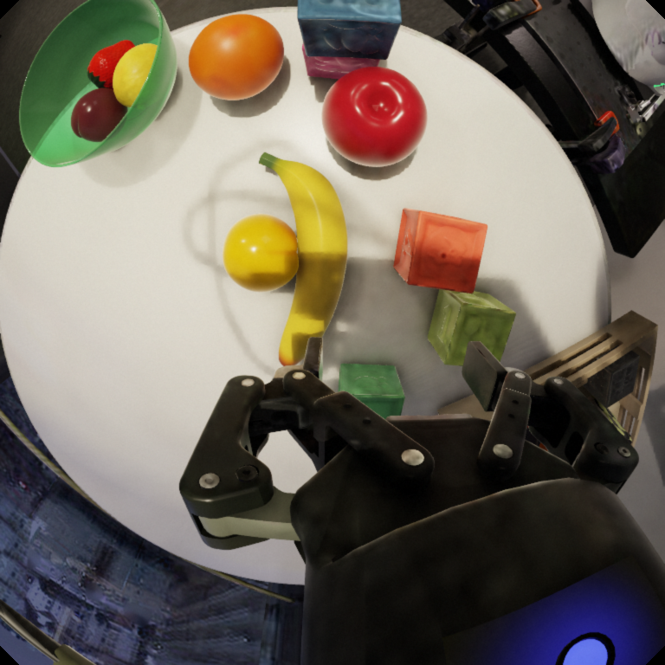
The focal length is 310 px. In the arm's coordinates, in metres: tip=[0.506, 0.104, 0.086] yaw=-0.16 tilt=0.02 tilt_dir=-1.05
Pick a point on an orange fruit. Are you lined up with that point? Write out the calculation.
Orange fruit: at (255, 46)
Going straight down, the gripper lands at: (370, 290)
Gap right in the picture ≈ -0.088 m
Gap up in the picture ≈ 0.187 m
Picture right, in the arm's axes = (cos(yaw), sin(yaw)) = (cos(-0.16), sin(-0.16)) = (0.987, -0.159)
Picture up, in the arm's axes = (-sin(yaw), cos(yaw)) = (0.159, 0.987)
Move = gap right × picture right + gap up × picture up = -0.088 × (0.987, -0.159) + 0.187 × (0.159, 0.987) = (-0.057, 0.199) m
Goal = tip + move = (0.506, 0.104) + (-0.057, 0.199) = (0.449, 0.303) m
Length of the move = √((-0.057)² + 0.199²) = 0.207 m
Lined up (within 0.02 m)? 0.207 ≥ 0.02, so no
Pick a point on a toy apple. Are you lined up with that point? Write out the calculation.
Toy apple: at (371, 114)
Going straight down, the gripper lands at: (370, 290)
Gap right in the picture ≈ -0.014 m
Gap up in the picture ≈ 0.132 m
Picture right, in the arm's axes = (cos(yaw), sin(yaw)) = (cos(-0.16), sin(-0.16)) = (0.987, -0.159)
Picture up, in the arm's axes = (-sin(yaw), cos(yaw)) = (0.159, 0.987)
Move = gap right × picture right + gap up × picture up = -0.014 × (0.987, -0.159) + 0.132 × (0.159, 0.987) = (0.007, 0.133) m
Goal = tip + move = (0.506, 0.104) + (0.007, 0.133) = (0.513, 0.237) m
Length of the move = √(0.007² + 0.133²) = 0.133 m
Lined up (within 0.02 m)? 0.133 ≥ 0.02, so no
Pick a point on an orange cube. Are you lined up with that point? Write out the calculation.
Orange cube: at (433, 264)
Going straight down, the gripper lands at: (370, 290)
Gap right in the picture ≈ 0.038 m
Gap up in the picture ≈ 0.035 m
Picture right, in the arm's axes = (cos(yaw), sin(yaw)) = (cos(-0.16), sin(-0.16)) = (0.987, -0.159)
Picture up, in the arm's axes = (-sin(yaw), cos(yaw)) = (0.159, 0.987)
Move = gap right × picture right + gap up × picture up = 0.038 × (0.987, -0.159) + 0.035 × (0.159, 0.987) = (0.043, 0.029) m
Goal = tip + move = (0.506, 0.104) + (0.043, 0.029) = (0.549, 0.133) m
Length of the move = √(0.043² + 0.029²) = 0.052 m
Lined up (within 0.02 m)? 0.052 ≥ 0.02, so no
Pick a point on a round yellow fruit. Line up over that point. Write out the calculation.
Round yellow fruit: at (249, 263)
Going straight down, the gripper lands at: (370, 290)
Gap right in the picture ≈ -0.091 m
Gap up in the picture ≈ 0.033 m
Picture right, in the arm's axes = (cos(yaw), sin(yaw)) = (cos(-0.16), sin(-0.16)) = (0.987, -0.159)
Picture up, in the arm's axes = (-sin(yaw), cos(yaw)) = (0.159, 0.987)
Move = gap right × picture right + gap up × picture up = -0.091 × (0.987, -0.159) + 0.033 × (0.159, 0.987) = (-0.085, 0.047) m
Goal = tip + move = (0.506, 0.104) + (-0.085, 0.047) = (0.421, 0.151) m
Length of the move = √((-0.085)² + 0.047²) = 0.097 m
Lined up already (within 0.02 m)? 0.097 ≥ 0.02, so no
